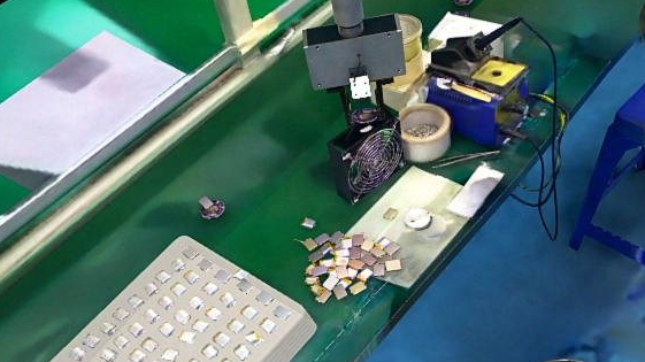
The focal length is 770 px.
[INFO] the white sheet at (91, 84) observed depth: 1.63 m.
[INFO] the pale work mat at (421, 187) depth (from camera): 1.33 m.
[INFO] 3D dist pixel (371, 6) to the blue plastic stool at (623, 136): 0.66 m.
